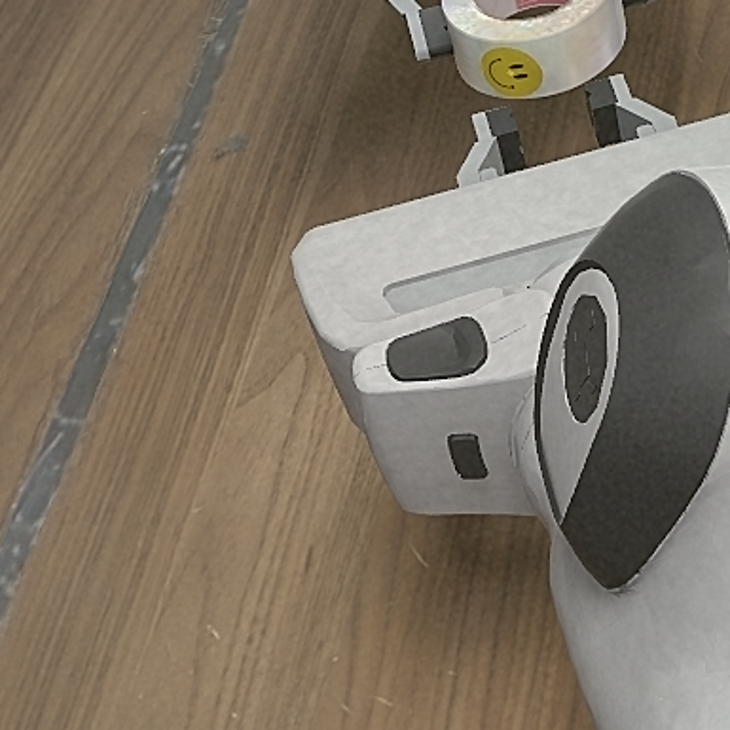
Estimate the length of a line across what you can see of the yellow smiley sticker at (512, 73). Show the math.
Physical span ≈ 2.3 cm
Edges: (483, 73), (541, 73)
Span in pixels = 541 − 483 = 58 px
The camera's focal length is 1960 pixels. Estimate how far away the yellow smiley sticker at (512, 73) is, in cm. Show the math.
Depth = focal length × physical span / span in pixels = 1960 × 2.3 / 58 = 77.7 cm
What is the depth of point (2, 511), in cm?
86.3
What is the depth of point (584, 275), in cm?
49.0
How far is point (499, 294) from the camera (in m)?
0.61
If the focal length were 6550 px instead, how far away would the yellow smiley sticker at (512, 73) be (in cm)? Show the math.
Depth = focal length × physical span / span in pixels = 6550 × 2.3 / 58 = 259.7 cm
